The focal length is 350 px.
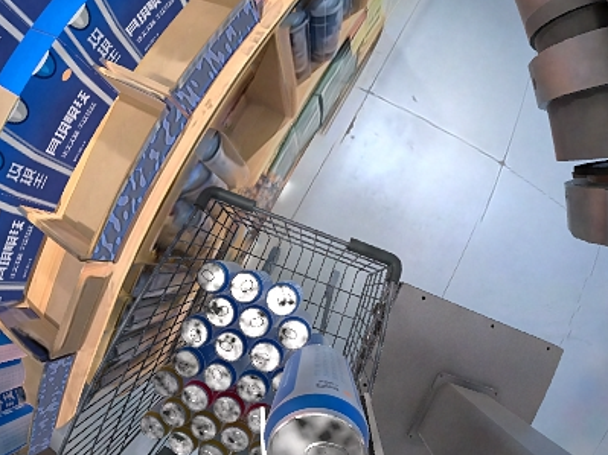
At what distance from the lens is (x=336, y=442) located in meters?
0.169

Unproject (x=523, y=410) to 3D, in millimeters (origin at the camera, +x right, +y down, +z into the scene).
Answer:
(579, 487, 714)

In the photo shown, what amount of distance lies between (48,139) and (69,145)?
0.045 metres

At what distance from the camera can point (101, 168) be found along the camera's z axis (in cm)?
44.8

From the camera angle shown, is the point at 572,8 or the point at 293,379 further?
the point at 293,379

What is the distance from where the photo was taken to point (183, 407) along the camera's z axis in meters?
0.604

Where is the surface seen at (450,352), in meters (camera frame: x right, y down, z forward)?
(0.347, 0.298, 0.748)

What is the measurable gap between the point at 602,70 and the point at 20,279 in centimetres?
64.9

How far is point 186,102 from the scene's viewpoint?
1.396 feet

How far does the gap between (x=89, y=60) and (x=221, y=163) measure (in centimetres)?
29.8

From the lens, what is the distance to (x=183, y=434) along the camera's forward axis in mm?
587

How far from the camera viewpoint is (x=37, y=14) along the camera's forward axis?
0.995 ft

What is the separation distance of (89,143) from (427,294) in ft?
2.440

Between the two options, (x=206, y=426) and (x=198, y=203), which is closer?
(x=198, y=203)

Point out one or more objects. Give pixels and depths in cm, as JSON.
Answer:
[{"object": "tall blue can", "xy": [320, 449], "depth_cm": 16.8}, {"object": "blue box", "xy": [38, 166], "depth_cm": 37.7}, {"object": "tan strip", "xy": [0, 101], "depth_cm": 29.1}]

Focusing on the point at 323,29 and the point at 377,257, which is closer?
the point at 377,257

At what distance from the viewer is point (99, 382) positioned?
532 millimetres

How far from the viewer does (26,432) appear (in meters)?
0.350
